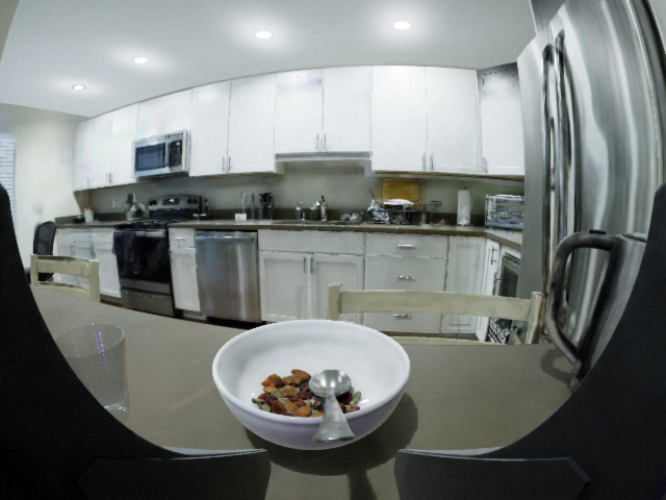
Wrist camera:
[request] How far ahead of the fingertips, along the approach axis, is the silver spoon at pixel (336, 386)?
A. 4 centimetres B. 17 centimetres C. 2 centimetres D. 8 centimetres
[reply] B
[request] How far ahead of the fingertips, along the approach axis, is the spot at pixel (134, 339)?
A. 29 centimetres B. 18 centimetres C. 11 centimetres
[reply] A
[request] How far ahead of the fingertips, along the approach axis, is the spot at pixel (251, 339)?
A. 37 centimetres B. 19 centimetres
[reply] B
[request] How far ahead of the fingertips, along the approach axis, is the spot at pixel (464, 390)?
A. 19 centimetres B. 9 centimetres C. 13 centimetres
[reply] A
[request] Is the target, the spot at pixel (464, 390), left or right of where the fingers are?
A. right B. left
[reply] A
[request] Is the robot's tool lined up with the spot at pixel (251, 339), allowing 4.4 centimetres of error?
A. No B. Yes
[reply] A
